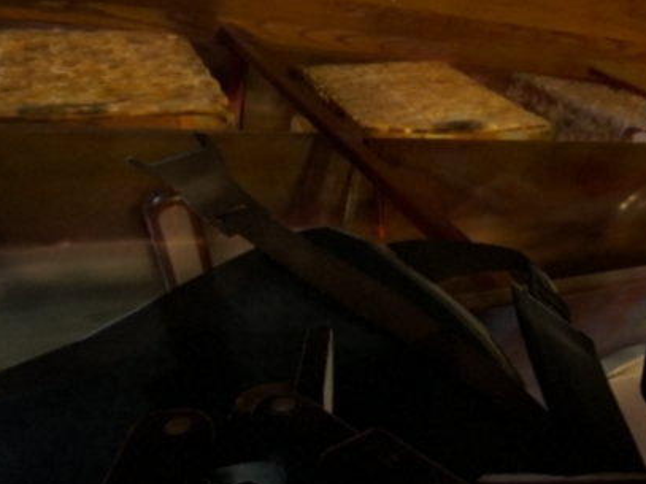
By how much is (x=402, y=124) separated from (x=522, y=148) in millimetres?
162

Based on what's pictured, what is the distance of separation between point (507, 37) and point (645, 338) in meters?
0.892

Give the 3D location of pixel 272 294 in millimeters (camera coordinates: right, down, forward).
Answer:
(-18, 20, 213)

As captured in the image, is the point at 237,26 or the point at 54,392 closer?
the point at 54,392

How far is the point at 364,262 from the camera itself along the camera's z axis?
0.224 meters

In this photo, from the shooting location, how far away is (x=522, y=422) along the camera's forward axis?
22.5 centimetres

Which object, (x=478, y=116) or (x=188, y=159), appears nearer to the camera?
(x=188, y=159)

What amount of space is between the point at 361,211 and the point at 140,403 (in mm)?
489

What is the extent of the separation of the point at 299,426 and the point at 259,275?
4.78 inches

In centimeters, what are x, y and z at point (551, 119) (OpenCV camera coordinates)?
(43.5, -23.2, 102.9)

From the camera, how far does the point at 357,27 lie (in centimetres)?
102.8

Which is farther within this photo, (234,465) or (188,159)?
(188,159)

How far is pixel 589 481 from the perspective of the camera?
8.6 centimetres

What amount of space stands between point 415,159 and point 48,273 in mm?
396

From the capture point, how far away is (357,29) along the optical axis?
1.029m

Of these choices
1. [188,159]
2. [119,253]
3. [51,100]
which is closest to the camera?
[188,159]

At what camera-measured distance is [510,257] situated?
30.0 centimetres

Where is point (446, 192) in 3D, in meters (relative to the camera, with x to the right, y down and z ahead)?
(0.157, -0.062, 0.695)

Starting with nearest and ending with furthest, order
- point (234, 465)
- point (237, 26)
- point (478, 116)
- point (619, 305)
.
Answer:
1. point (234, 465)
2. point (619, 305)
3. point (478, 116)
4. point (237, 26)

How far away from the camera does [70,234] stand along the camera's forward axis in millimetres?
563

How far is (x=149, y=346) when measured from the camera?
0.203 m

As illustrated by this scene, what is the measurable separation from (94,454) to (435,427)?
0.374 ft

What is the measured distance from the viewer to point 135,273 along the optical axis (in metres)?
0.611
